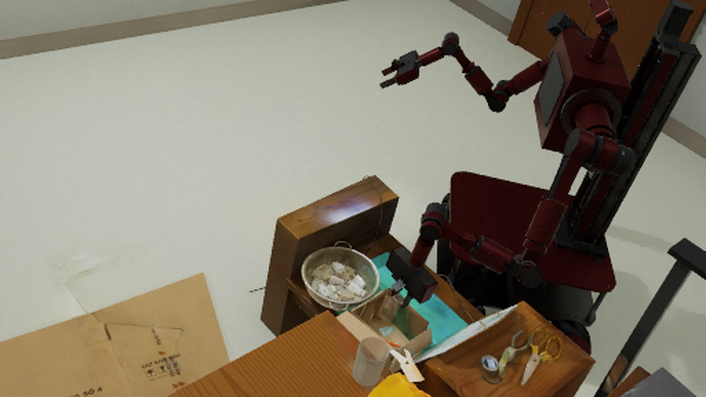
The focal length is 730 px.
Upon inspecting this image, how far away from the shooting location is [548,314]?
2641 millimetres

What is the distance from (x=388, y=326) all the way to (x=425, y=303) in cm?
17.4

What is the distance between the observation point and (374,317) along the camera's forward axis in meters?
2.265

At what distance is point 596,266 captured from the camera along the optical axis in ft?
8.589

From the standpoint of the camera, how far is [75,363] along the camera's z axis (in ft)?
7.431

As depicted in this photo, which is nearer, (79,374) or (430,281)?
(430,281)

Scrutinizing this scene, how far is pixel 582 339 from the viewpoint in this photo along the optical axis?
2547 millimetres

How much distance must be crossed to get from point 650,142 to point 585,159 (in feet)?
1.712

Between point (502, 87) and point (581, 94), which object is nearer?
point (581, 94)

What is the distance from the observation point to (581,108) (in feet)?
7.155

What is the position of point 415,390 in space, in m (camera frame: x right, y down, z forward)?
(0.154, 0.474, 1.804)

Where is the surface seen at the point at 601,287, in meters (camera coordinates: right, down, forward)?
(0.861, 0.308, 2.536)

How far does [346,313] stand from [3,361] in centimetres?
105.8

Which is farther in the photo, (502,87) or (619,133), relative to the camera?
(502,87)

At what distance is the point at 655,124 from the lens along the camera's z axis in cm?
236.5

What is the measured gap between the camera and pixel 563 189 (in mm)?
2035

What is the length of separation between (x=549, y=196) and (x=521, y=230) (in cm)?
65.9
